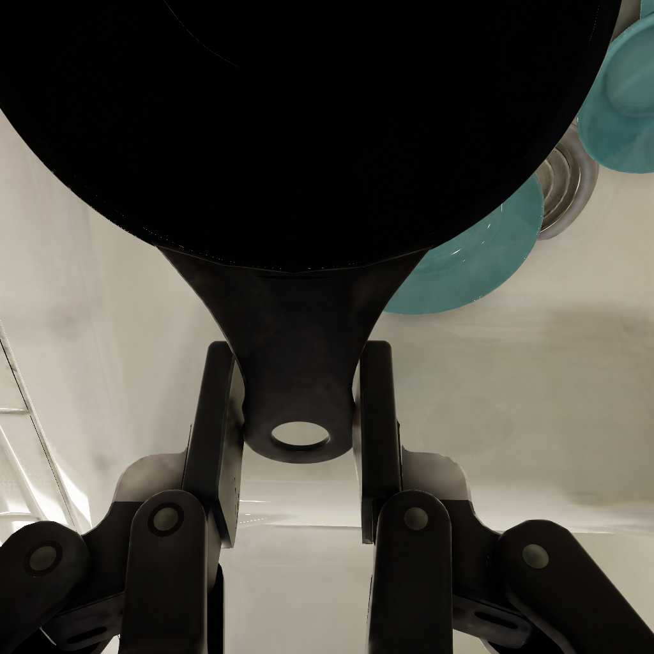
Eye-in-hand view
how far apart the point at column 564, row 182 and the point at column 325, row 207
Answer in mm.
Approximately 378 mm
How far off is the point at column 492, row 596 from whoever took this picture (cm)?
Approximately 9.7 cm
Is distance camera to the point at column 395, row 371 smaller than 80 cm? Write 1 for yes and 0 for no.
1
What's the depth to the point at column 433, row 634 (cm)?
Approximately 8.8 cm
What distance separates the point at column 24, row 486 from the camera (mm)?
Approximately 324 mm
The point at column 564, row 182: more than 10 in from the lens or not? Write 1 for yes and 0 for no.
1
